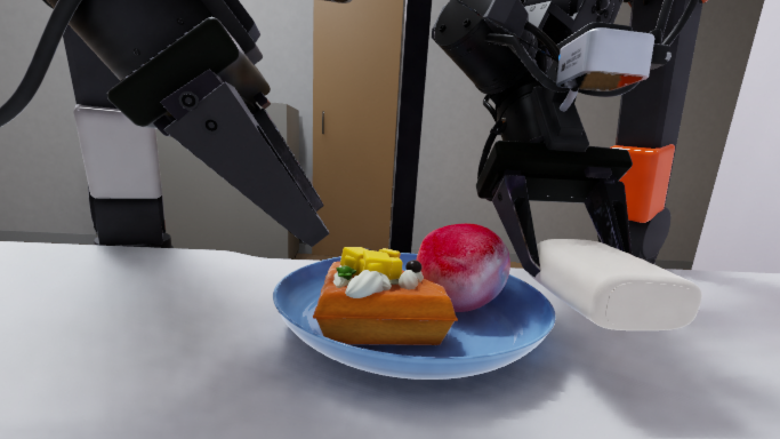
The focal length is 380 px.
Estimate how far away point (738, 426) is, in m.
0.200
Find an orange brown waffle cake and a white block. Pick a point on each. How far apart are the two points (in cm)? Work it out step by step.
Orange brown waffle cake: at (353, 310), depth ~ 23.1 cm
White block: at (592, 272), depth ~ 20.1 cm
Difference across the image ~ 13.4 cm
Depth difference = 23.1 - 20.1 = 3.0 cm
Straight-line distance = sqrt(difference across the image**2 + depth difference**2) = sqrt(13.4**2 + 3.0**2) = 13.7 cm
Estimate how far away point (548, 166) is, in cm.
27.3
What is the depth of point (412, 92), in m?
0.480
